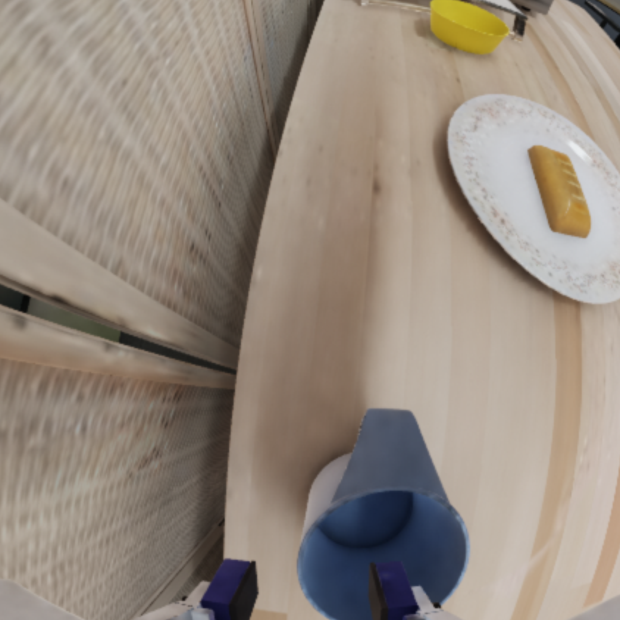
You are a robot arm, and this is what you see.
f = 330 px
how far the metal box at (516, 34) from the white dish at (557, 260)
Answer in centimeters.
It's about 44.7 cm.
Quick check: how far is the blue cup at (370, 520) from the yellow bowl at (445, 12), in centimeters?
64.6 cm
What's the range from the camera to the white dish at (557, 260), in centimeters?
That's 23.3 cm.
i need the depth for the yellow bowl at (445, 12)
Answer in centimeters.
Looks like 33.4 cm.
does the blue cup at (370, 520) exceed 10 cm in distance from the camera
Yes
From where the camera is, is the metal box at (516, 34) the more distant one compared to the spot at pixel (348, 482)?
Yes
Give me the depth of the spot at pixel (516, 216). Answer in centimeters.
25.0 cm from the camera.
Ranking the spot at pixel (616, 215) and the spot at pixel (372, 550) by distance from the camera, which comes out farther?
The spot at pixel (616, 215) is further.
